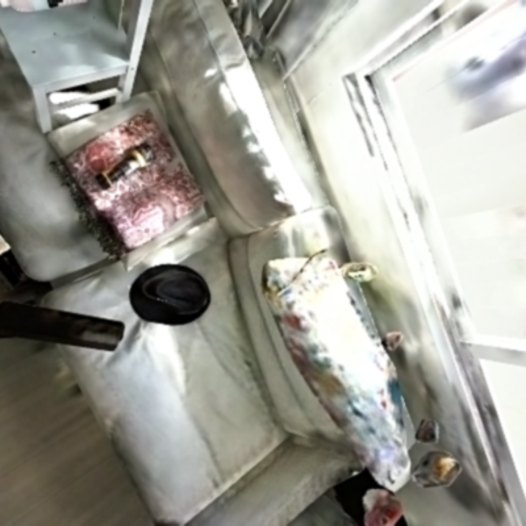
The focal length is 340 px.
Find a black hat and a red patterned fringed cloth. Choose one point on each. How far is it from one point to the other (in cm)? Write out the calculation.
Black hat: at (165, 288), depth ≈ 110.2 cm
Red patterned fringed cloth: at (150, 195), depth ≈ 109.1 cm
Offset across the image ≈ 30.0 cm
Depth offset = 110.2 - 109.1 = 1.1 cm
Distance = √(offset across the image² + depth offset²) = √(30.0² + 1.1²) = 30.0 cm
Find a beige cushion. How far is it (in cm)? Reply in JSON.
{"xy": [95, 124], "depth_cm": 109.6}
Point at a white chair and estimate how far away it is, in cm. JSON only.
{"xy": [83, 50], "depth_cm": 88.2}
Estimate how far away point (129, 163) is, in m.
1.07
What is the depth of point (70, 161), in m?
1.04
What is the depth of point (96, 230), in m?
1.07
